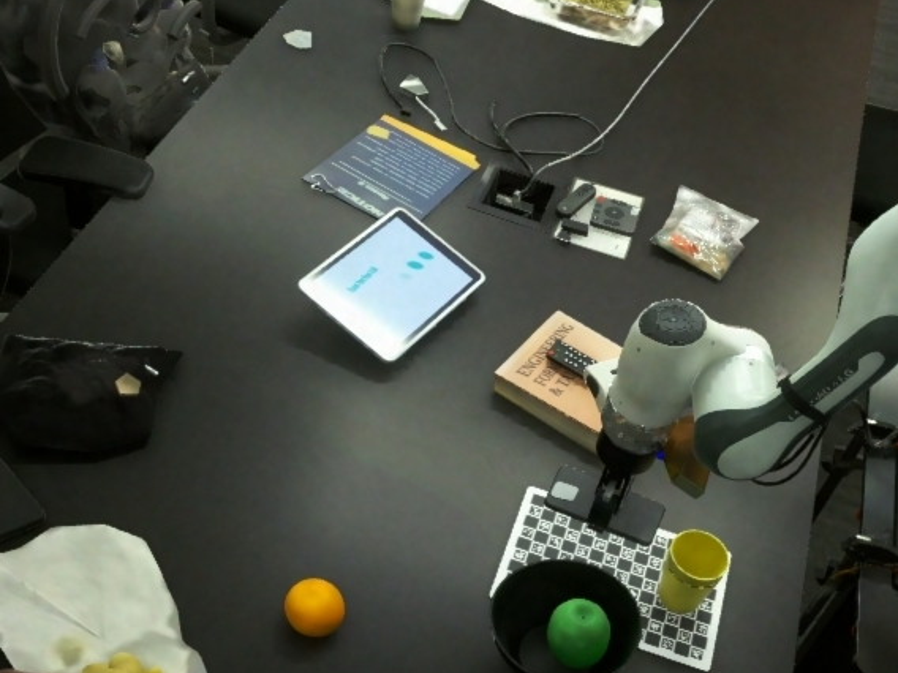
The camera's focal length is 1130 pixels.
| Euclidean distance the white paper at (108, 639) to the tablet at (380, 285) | 0.68 m |
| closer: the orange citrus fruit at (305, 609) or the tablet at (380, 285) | The orange citrus fruit |
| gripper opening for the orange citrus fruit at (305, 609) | 0.07 m |
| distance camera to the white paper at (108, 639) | 1.36 m |
